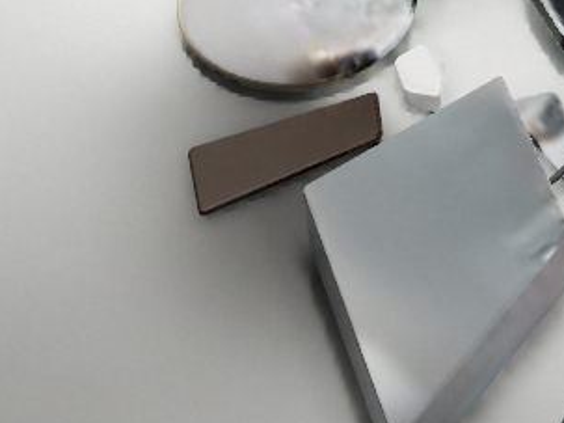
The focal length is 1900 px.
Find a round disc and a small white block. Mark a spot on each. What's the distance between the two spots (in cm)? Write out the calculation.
Round disc: pixel (295, 0), depth ≈ 106.1 cm
Small white block: pixel (419, 88), depth ≈ 101.7 cm
Gap across the image ≈ 8.6 cm
Depth gap = 106.1 − 101.7 = 4.4 cm
Total distance = √(gap across the image² + depth gap²) = √(8.6² + 4.4²) = 9.7 cm
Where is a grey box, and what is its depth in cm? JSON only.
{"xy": [406, 259], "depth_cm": 90.5}
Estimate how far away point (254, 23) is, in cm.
105.3
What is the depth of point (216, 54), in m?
1.042
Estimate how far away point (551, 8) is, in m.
1.025
